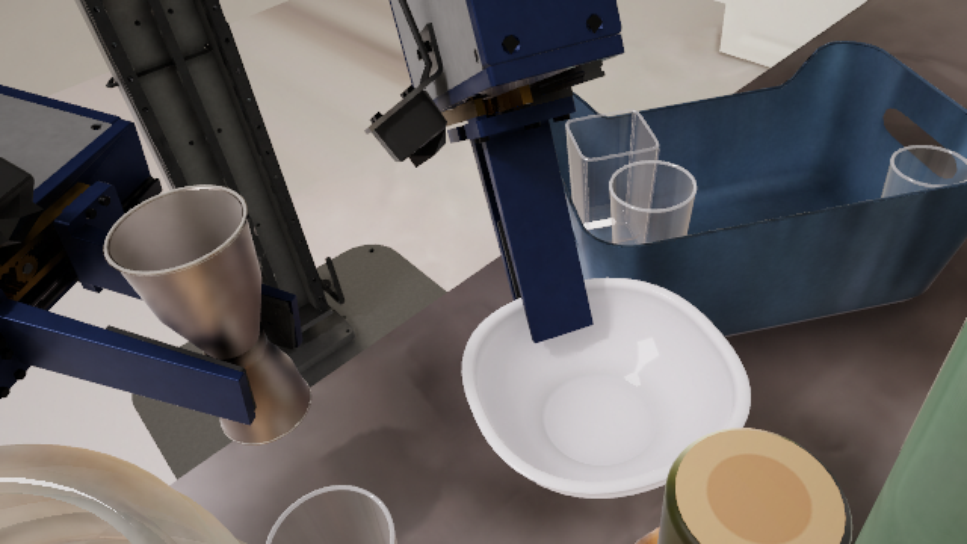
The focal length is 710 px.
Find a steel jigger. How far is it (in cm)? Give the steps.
Position in the image: (189, 242)
Endpoints: (152, 197), (304, 418)
Apparent size = sqrt((304 - 152)**2 + (418 - 197)**2) = 268 px
Physical size ~ 9.5 cm
Depth = focal length * physical size / apparent size = 710 * 9.5 / 268 = 25.2 cm
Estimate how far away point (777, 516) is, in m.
0.111
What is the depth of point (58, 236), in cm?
27.0
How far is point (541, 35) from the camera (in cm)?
20.7
